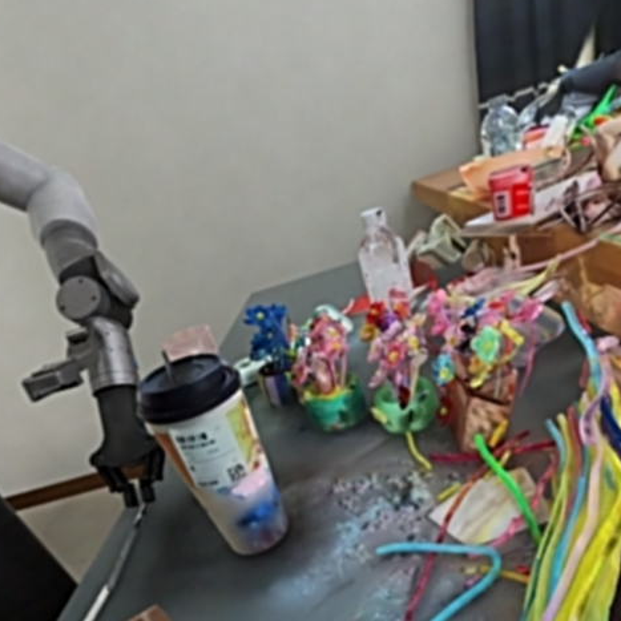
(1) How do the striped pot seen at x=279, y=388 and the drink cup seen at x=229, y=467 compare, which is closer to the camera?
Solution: The drink cup
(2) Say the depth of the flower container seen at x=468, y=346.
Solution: 0.42 m
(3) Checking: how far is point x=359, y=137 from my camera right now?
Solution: 1.88 m
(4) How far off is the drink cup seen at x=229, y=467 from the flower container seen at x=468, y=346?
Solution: 0.24 m
